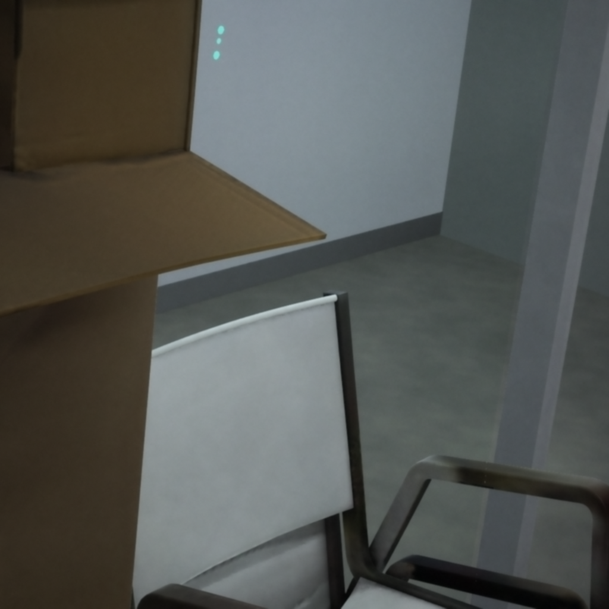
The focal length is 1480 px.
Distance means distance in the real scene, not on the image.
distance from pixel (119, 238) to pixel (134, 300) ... 21.3 cm
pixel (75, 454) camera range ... 121.5 cm
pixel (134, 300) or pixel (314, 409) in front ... pixel (134, 300)
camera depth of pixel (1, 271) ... 90.6 cm
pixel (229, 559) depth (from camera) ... 197.2 cm
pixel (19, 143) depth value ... 104.4 cm
